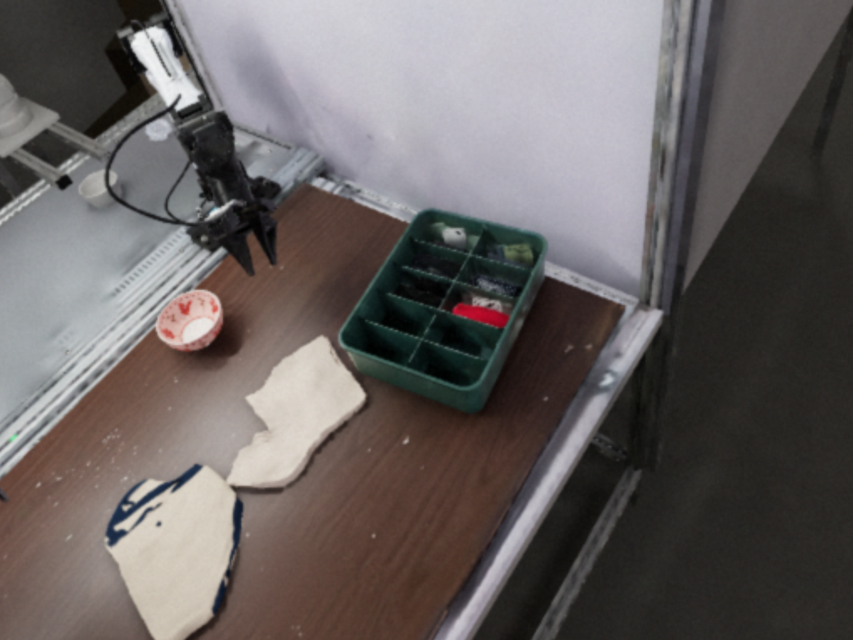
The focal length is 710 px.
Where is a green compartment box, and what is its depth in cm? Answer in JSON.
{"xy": [392, 339], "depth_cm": 110.7}
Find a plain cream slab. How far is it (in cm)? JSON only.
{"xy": [289, 411], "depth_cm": 109.9}
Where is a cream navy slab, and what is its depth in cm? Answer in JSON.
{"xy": [175, 552], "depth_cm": 96.6}
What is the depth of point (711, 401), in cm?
177.3
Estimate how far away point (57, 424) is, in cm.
116.8
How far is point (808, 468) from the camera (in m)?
1.619
